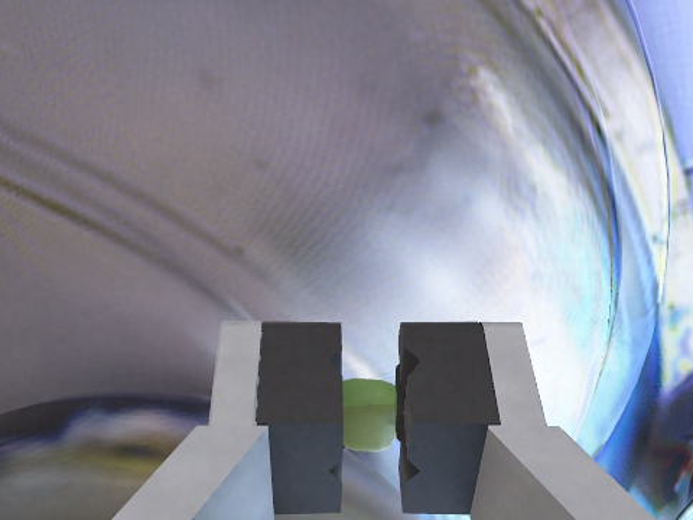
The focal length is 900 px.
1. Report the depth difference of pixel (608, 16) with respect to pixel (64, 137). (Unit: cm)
~4.3 centimetres
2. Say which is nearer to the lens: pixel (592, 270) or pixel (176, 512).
pixel (176, 512)
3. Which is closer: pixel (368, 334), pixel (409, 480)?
pixel (409, 480)
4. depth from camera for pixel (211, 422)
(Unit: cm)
~9.6 centimetres
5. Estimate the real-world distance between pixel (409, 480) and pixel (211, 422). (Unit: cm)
~2.4 centimetres
